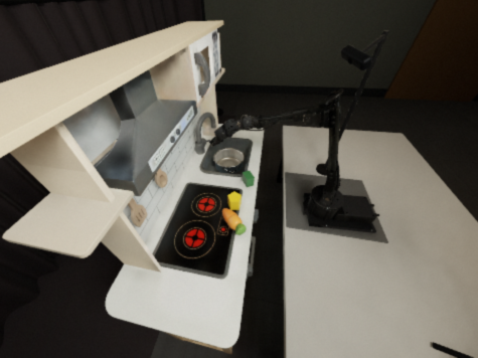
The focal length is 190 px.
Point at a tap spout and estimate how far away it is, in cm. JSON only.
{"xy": [201, 120], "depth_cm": 69.2}
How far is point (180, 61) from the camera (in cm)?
40.7
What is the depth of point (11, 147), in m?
0.130
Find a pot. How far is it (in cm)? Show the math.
Pixel: (225, 160)
Endpoints: (214, 160), (242, 160)
Size in pixels = 242 − 214 = 28 px
Real size ≈ 11.9 cm
Distance = focal length × real size ÷ size in pixels = 190 × 11.9 ÷ 28 = 80.8 cm
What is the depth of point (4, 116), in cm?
14.8
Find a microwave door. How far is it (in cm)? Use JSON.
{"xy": [205, 54], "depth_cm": 51.8}
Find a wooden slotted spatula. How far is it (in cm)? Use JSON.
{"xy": [137, 215], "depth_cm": 41.4}
